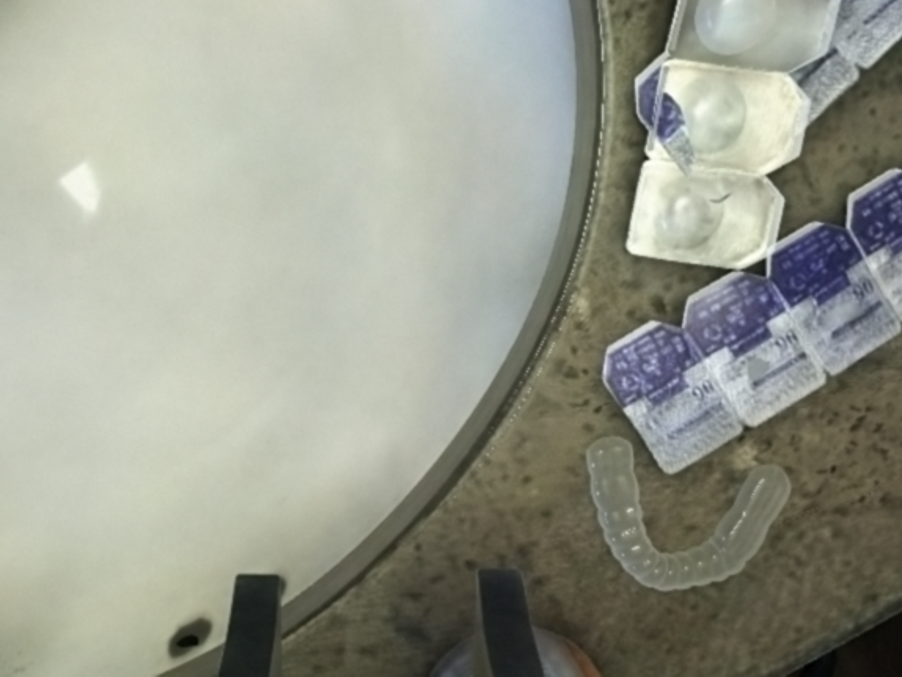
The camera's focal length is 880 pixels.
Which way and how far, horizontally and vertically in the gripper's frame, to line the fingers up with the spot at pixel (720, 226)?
right 10.8 cm / up 3.4 cm
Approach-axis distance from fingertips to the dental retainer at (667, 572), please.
approximately 11.5 cm
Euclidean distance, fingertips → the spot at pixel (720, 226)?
approximately 17.8 cm
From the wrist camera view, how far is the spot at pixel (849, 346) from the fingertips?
approximately 20.0 cm
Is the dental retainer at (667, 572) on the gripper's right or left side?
right
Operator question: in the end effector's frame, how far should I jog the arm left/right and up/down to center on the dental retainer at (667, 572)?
right 9.8 cm / down 7.6 cm
